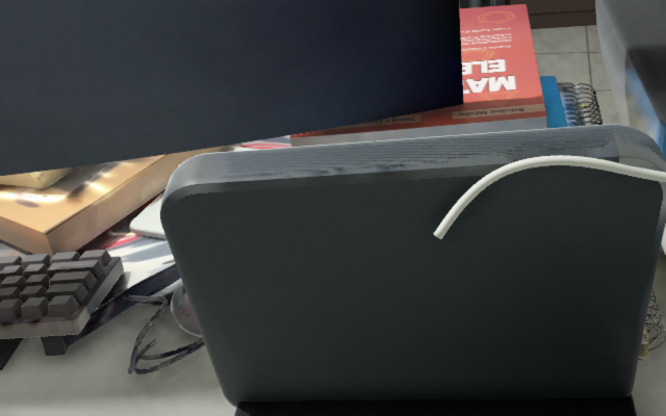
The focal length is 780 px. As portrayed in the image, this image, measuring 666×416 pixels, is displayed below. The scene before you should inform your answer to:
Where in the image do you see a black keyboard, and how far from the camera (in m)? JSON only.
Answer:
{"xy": [53, 289], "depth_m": 0.558}

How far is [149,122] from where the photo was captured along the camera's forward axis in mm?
522

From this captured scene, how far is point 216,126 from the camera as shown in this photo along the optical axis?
20.90 inches

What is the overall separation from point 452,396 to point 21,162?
0.329 meters

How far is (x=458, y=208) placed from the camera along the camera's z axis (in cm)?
33.7

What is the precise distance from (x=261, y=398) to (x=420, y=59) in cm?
24.2

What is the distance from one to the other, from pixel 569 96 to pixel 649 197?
0.338 m

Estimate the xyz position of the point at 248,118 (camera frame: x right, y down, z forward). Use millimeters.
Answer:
(-57, -61, 529)

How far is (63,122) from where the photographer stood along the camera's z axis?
1.685 ft

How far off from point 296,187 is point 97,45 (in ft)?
0.667

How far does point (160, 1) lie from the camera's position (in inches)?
18.45

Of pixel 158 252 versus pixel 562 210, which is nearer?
pixel 562 210

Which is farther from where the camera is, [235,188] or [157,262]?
[157,262]

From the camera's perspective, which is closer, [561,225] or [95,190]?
[561,225]

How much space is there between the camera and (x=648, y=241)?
0.353 meters

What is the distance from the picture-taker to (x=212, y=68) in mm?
500

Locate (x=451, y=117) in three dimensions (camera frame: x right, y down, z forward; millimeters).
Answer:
(81, -63, 538)

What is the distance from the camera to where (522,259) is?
14.42 inches
